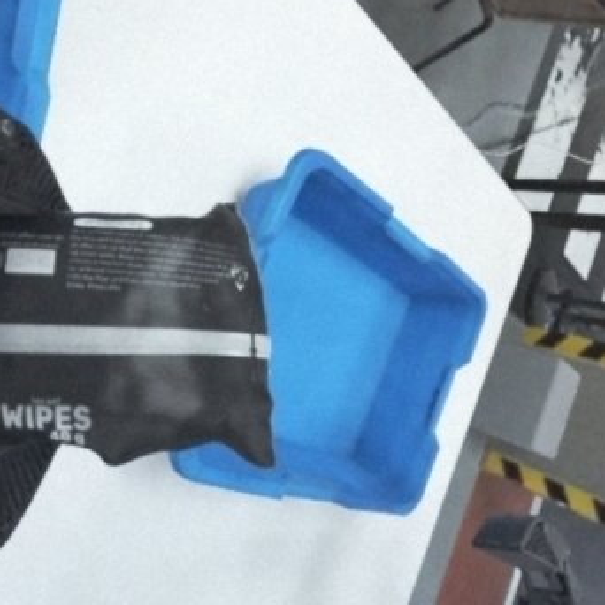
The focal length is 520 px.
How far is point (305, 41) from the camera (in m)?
0.439
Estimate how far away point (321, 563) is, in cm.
55.3
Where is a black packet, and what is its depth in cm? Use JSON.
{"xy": [142, 310], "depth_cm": 15.1}
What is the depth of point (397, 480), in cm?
51.9
